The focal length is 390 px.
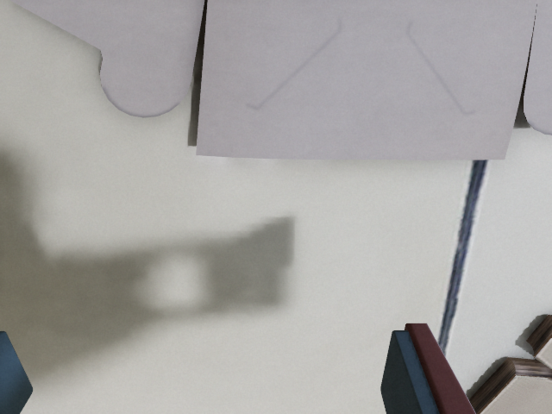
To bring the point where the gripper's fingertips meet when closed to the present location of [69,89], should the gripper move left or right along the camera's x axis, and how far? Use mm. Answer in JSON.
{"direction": "left", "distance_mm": 44}

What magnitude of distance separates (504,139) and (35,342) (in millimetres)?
192

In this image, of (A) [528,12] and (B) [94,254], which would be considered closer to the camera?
(A) [528,12]

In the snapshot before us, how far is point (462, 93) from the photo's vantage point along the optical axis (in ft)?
0.362

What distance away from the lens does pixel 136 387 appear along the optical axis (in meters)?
0.181

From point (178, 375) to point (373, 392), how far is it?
0.310 feet

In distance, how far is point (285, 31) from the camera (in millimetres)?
100

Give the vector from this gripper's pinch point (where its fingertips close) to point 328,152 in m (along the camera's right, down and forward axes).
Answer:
(0.031, -0.042, 0.018)

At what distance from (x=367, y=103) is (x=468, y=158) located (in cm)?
3.8

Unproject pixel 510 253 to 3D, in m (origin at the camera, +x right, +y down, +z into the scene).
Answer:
(0.091, 0.018, 0.153)

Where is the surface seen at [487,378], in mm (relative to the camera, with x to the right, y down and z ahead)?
(103, 83, 191)

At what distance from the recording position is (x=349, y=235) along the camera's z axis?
5.69 inches

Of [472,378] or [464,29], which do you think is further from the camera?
[472,378]

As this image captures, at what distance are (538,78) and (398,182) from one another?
0.160 feet

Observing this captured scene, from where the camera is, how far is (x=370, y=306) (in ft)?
0.535

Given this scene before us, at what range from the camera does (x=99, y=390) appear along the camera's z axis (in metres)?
0.181

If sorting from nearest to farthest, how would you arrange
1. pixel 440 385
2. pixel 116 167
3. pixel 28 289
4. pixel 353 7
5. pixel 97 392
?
pixel 440 385, pixel 353 7, pixel 116 167, pixel 28 289, pixel 97 392

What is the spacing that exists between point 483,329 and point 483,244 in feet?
0.156

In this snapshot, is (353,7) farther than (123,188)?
No

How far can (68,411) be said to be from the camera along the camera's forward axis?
0.187 meters

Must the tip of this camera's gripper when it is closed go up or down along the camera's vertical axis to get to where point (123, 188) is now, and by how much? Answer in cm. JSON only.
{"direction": "up", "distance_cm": 3.3}

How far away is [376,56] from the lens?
0.104 metres

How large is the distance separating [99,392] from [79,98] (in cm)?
13.7

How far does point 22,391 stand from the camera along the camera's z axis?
0.085m

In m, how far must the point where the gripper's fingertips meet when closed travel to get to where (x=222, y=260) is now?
0.052

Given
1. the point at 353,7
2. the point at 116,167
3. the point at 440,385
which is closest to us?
the point at 440,385

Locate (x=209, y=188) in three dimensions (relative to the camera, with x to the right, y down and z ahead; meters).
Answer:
(-0.023, -0.006, 0.132)
